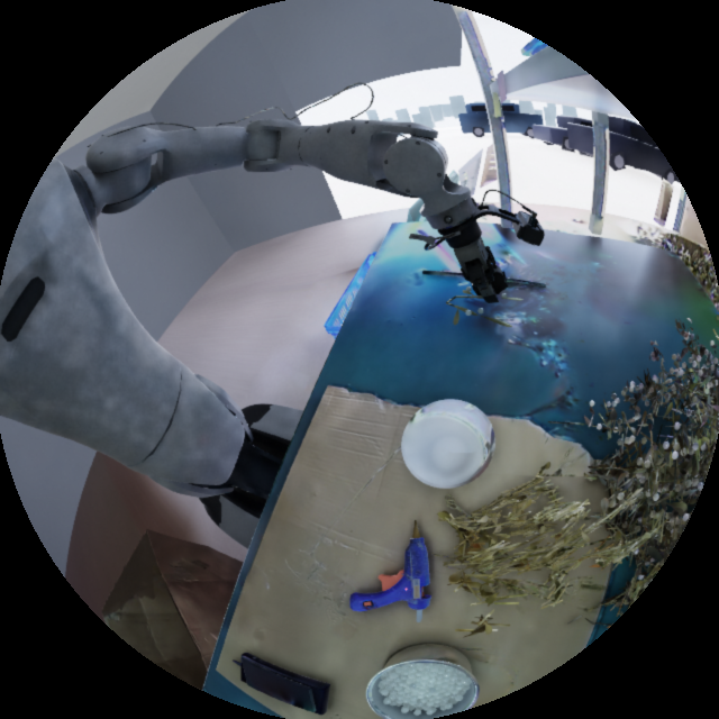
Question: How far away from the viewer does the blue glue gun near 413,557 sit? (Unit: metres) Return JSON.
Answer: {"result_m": 0.235}

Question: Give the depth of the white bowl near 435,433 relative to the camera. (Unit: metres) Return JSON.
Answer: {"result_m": 0.343}

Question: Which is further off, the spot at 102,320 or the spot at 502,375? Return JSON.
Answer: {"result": "spot at 502,375"}

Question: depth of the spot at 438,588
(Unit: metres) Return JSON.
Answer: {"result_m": 0.213}

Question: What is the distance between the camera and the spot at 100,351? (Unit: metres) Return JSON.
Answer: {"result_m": 0.189}

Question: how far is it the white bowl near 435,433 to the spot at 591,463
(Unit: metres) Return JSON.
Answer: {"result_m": 0.250}

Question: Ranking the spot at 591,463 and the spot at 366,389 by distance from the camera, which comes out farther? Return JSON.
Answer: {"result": "spot at 366,389"}

